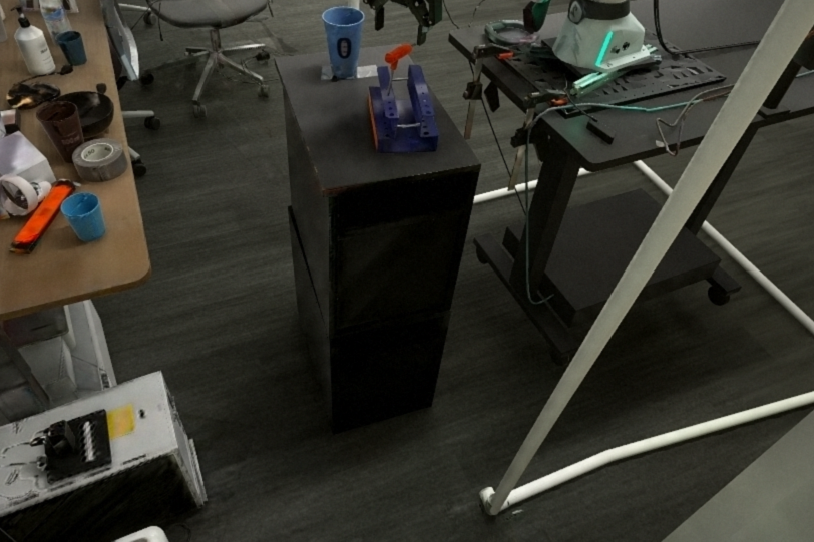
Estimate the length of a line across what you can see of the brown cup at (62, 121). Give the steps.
Real size ≈ 11.9 cm
Edges: (51, 103), (78, 147)
Size in pixels = √((78 - 51)² + (147 - 103)²) = 52 px
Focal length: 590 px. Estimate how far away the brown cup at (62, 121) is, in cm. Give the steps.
Distance from the camera = focal length · real size / size in pixels = 590 · 11.9 / 52 = 135.0 cm
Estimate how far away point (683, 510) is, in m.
1.671
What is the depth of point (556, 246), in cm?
196.4
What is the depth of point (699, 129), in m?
1.240
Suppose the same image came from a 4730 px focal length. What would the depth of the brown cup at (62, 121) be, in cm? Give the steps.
Distance from the camera = focal length · real size / size in pixels = 4730 · 11.9 / 52 = 1082.4 cm
